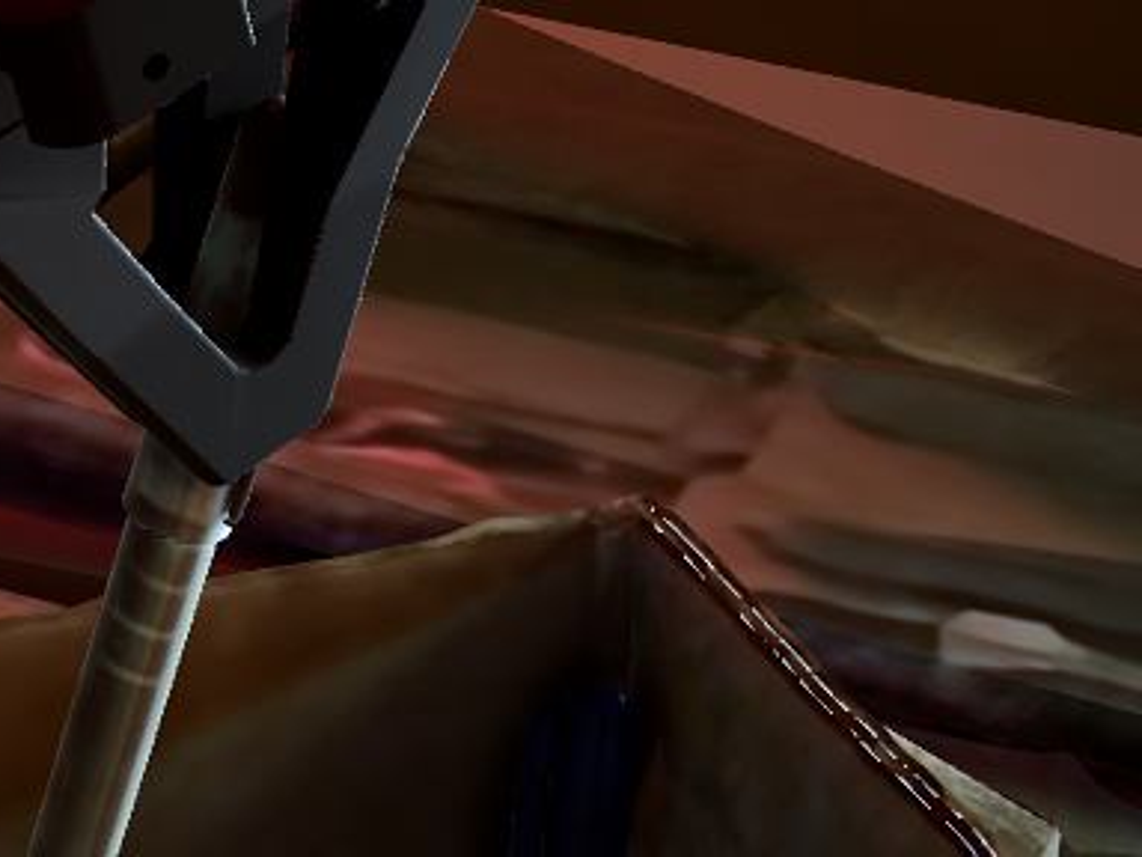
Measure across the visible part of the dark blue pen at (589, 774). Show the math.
Physical size ≈ 1.3 cm
Edges: (517, 768), (633, 778)
Size in the image = √((633 - 517)² + (778 - 768)²) = 116 px
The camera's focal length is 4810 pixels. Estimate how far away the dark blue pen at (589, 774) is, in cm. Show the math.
Depth = focal length · physical size / size in the image = 4810 · 1.3 / 116 = 53.9 cm
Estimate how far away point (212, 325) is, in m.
0.463
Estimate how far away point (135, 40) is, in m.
0.366
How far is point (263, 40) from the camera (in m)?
0.459
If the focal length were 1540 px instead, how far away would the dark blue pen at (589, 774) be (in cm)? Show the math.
Depth = focal length · physical size / size in the image = 1540 · 1.3 / 116 = 17.3 cm
